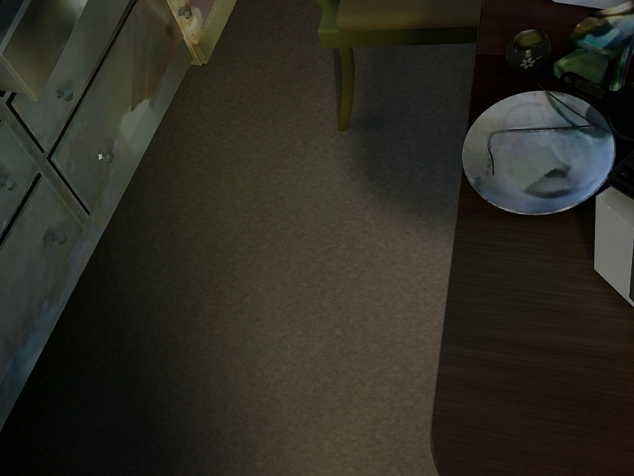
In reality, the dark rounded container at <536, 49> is 0.07 m wide.
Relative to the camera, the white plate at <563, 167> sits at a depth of 1.45 m.
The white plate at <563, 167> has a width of 0.22 m.
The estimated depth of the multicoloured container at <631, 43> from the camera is 1.53 m.
